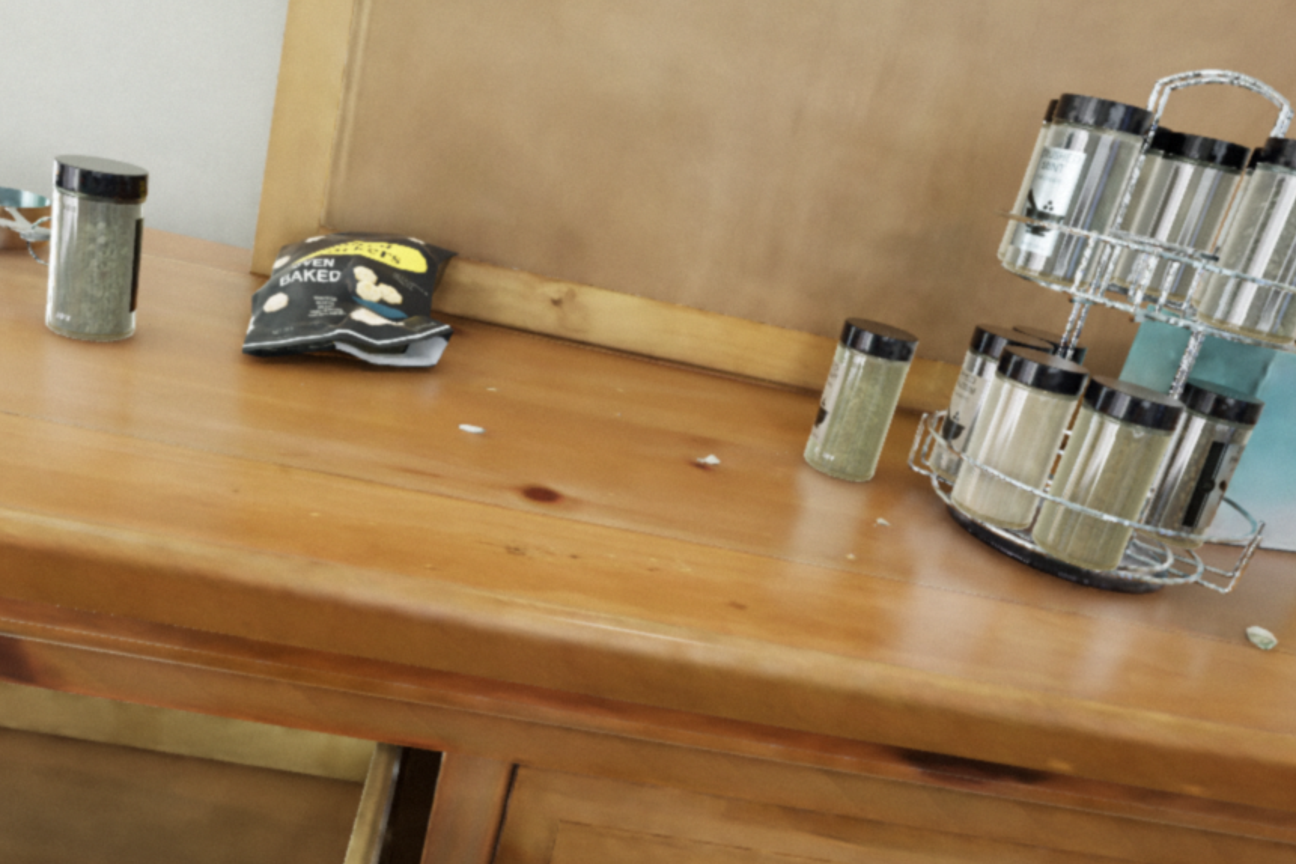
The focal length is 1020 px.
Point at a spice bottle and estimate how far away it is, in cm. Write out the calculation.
Pixel: (860, 425)
Opposite edges: (836, 476), (873, 355)
Apparent size = sqrt((873 - 836)**2 + (476 - 355)**2) = 127 px
Real size ~ 7.6 cm
Distance from the camera = focal length * real size / apparent size = 1020 * 7.6 / 127 = 61.0 cm
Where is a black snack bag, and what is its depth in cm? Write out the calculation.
Pixel: (307, 315)
Opposite edges: (255, 290), (431, 302)
Apparent size = sqrt((431 - 255)**2 + (302 - 290)**2) = 176 px
Real size ~ 10.9 cm
Distance from the camera = focal length * real size / apparent size = 1020 * 10.9 / 176 = 63.2 cm
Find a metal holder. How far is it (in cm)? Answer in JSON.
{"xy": [1280, 101], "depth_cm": 49.1}
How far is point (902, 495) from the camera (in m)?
0.606
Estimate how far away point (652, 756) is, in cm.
47.2
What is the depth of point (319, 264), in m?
0.629
